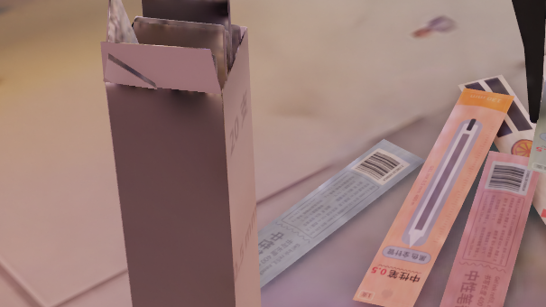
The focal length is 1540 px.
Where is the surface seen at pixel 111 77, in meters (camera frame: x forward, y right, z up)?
(0.529, -0.055, 0.026)

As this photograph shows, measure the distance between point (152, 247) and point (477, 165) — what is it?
0.823 ft

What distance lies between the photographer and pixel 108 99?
1.775ft

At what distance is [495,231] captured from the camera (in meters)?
0.74

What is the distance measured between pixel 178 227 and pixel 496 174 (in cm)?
24.8

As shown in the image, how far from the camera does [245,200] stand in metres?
0.59

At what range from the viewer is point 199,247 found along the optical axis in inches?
22.68

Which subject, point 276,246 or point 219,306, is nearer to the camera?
point 219,306

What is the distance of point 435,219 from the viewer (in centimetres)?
74.8

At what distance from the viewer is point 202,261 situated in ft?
1.90

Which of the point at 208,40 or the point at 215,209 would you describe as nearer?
the point at 208,40

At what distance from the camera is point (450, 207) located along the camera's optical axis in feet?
2.48

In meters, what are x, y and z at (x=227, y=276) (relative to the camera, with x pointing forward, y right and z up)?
(0.583, -0.017, -0.047)

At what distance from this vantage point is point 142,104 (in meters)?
0.54

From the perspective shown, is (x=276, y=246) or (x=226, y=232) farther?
(x=276, y=246)

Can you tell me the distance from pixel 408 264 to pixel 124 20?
26.0 cm

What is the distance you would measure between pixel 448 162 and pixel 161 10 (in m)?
0.27
